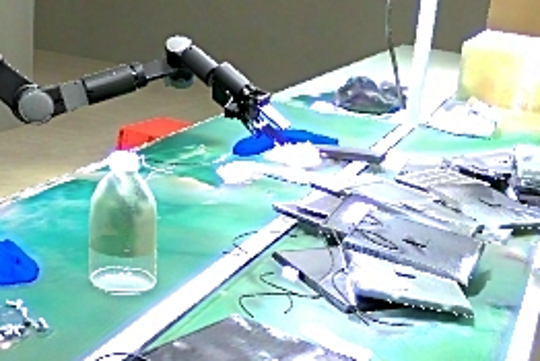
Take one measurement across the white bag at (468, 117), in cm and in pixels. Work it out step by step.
Real size ~ 16.0 cm
Opposite edges: (440, 109), (496, 126)
Size in pixels = sqrt((496 - 440)**2 + (126 - 109)**2) = 59 px
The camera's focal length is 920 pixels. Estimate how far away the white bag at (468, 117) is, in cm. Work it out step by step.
Distance from the camera = focal length * real size / size in pixels = 920 * 16.0 / 59 = 249.5 cm
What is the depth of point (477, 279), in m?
1.430
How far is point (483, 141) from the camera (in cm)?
246.7
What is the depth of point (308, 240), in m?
1.504
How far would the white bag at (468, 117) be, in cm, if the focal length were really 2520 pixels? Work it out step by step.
Distance from the camera = focal length * real size / size in pixels = 2520 * 16.0 / 59 = 683.4 cm
